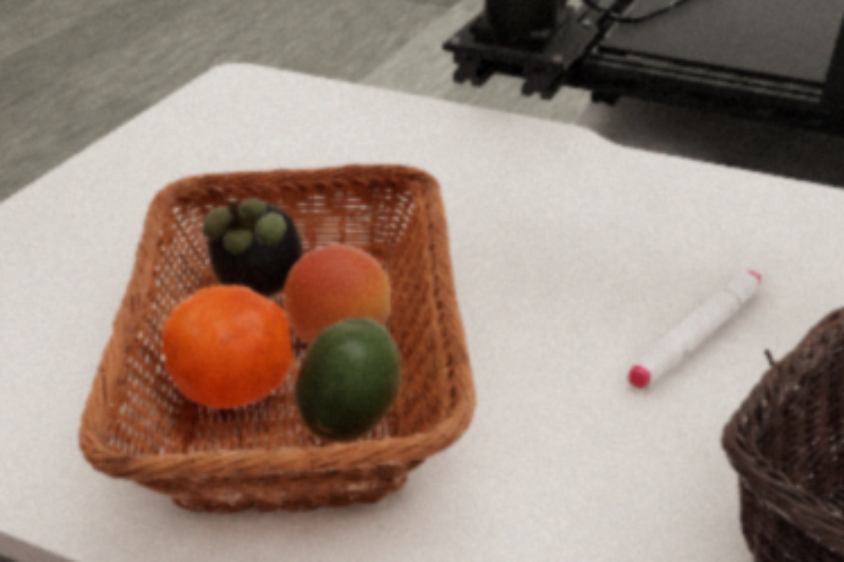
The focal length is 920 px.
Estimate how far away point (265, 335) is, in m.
0.513
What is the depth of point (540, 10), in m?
0.854
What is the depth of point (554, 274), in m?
0.683
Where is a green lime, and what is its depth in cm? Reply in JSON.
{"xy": [341, 362], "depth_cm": 47.0}
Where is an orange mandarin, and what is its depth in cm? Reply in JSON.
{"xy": [213, 353], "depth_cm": 50.1}
